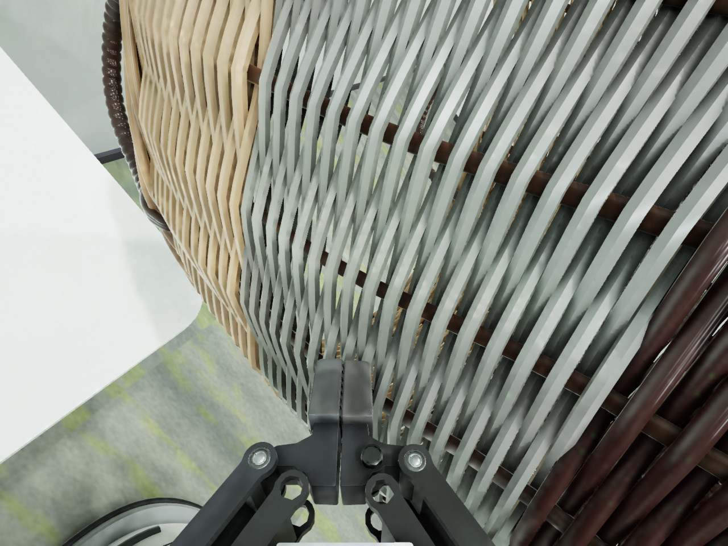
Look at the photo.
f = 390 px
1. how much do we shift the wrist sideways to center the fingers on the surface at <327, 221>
0.4 cm to the left to line up with the surface at <327, 221>.
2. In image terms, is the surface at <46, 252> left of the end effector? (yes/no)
yes
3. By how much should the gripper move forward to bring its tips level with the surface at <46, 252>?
I'd say 20.8 cm.
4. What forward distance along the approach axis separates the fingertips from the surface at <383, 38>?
Around 2.9 cm to go.
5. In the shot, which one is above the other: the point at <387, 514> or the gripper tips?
The gripper tips appear above the point at <387, 514> in the shot.
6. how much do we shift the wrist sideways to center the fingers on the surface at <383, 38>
About 1.0 cm to the right, I think.
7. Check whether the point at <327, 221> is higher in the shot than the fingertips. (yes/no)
Yes.
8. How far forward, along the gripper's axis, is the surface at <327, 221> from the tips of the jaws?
Around 1.9 cm to go.
